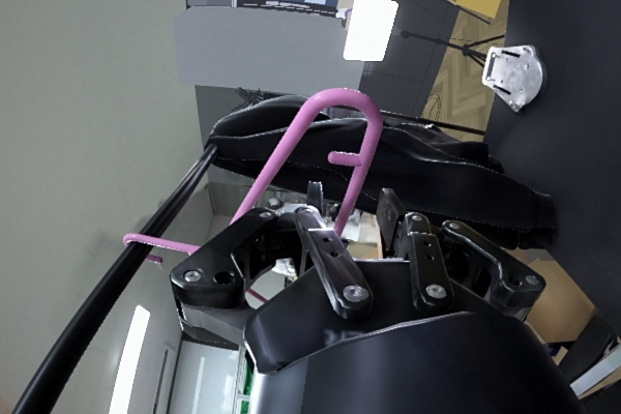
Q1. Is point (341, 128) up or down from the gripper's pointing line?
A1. down

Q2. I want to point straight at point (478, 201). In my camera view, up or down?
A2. down

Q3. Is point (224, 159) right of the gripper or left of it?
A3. left

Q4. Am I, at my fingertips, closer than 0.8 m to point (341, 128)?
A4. Yes

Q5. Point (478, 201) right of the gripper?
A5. Yes

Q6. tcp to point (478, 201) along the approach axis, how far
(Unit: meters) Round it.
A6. 0.28

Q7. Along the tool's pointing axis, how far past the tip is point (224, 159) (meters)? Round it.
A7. 0.35

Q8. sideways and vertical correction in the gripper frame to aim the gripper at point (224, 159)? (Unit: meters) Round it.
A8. left by 0.19, down by 0.08

